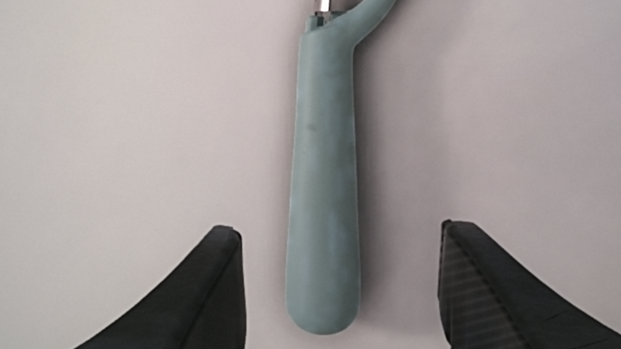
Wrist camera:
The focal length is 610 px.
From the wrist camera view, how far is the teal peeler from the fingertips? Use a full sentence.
From the fingertips, the distance to the teal peeler comes to 8.4cm.
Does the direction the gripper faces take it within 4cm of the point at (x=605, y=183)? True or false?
False.
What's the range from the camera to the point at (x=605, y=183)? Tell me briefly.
The depth of the point at (x=605, y=183) is 20.6cm.
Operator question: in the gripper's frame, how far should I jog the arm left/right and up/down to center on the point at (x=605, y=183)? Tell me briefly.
The gripper should go 9.0cm to the right and 2.0cm down.
